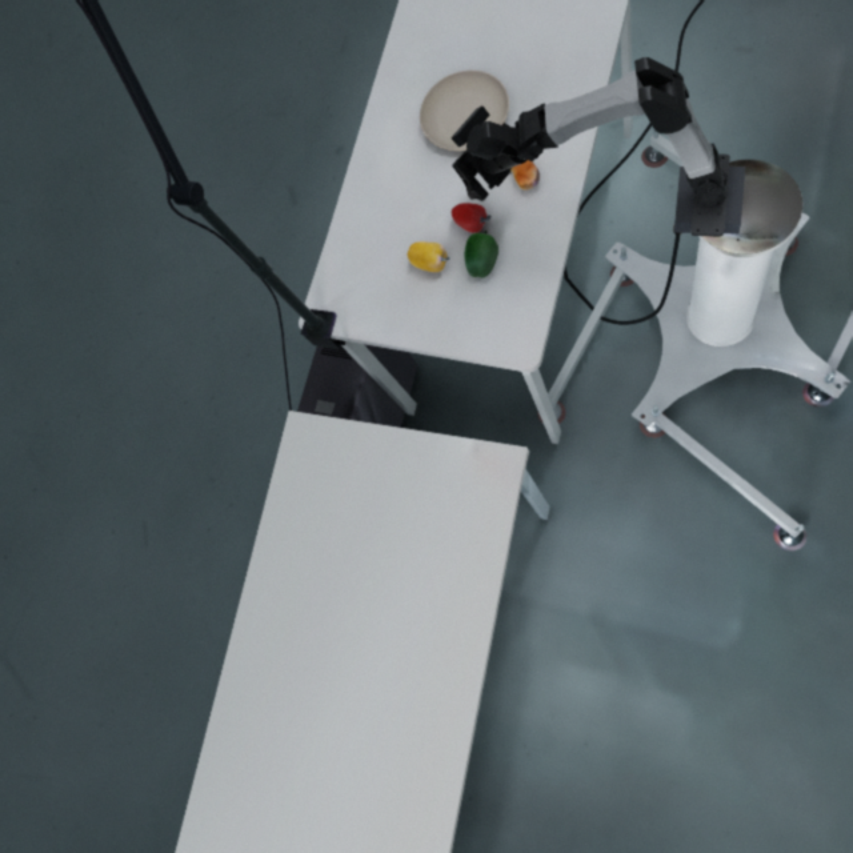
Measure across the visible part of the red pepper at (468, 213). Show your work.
True span ≈ 8.0 cm
Opposite edges: (458, 203), (482, 227)
Apparent span = √((482 - 458)² + (227 - 203)²) = 34 px
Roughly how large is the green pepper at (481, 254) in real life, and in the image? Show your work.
True span ≈ 9.7 cm
Opposite edges: (481, 233), (481, 276)
Apparent span = 276 - 233 = 43 px
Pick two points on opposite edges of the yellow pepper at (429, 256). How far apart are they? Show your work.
True span ≈ 9.9 cm
Opposite edges: (406, 254), (448, 258)
Apparent span = √((448 - 406)² + (258 - 254)²) = 42 px
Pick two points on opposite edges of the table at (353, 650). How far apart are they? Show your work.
True span ≈ 59.8 cm
Opposite edges: (234, 619), (483, 684)
Apparent span = √((483 - 234)² + (684 - 619)²) = 257 px
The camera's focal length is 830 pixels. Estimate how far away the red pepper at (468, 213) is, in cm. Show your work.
Distance = focal length × true span / apparent span = 830 × 8.0 / 34 = 195.3 cm
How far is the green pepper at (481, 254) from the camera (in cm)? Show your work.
Distance = focal length × true span / apparent span = 830 × 9.7 / 43 = 187.2 cm
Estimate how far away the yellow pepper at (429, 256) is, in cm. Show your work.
Distance = focal length × true span / apparent span = 830 × 9.9 / 42 = 195.6 cm
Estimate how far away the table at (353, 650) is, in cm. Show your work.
Distance = focal length × true span / apparent span = 830 × 59.8 / 257 = 193.1 cm
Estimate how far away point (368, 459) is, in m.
1.949
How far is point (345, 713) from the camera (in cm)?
180.6
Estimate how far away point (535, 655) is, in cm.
246.4
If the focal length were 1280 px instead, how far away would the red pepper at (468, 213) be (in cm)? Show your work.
Distance = focal length × true span / apparent span = 1280 × 8.0 / 34 = 301.2 cm
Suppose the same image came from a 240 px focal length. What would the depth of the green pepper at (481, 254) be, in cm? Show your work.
Distance = focal length × true span / apparent span = 240 × 9.7 / 43 = 54.1 cm
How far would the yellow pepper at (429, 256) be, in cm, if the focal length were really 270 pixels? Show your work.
Distance = focal length × true span / apparent span = 270 × 9.9 / 42 = 63.6 cm
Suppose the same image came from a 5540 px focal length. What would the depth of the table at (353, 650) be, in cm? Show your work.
Distance = focal length × true span / apparent span = 5540 × 59.8 / 257 = 1289.1 cm
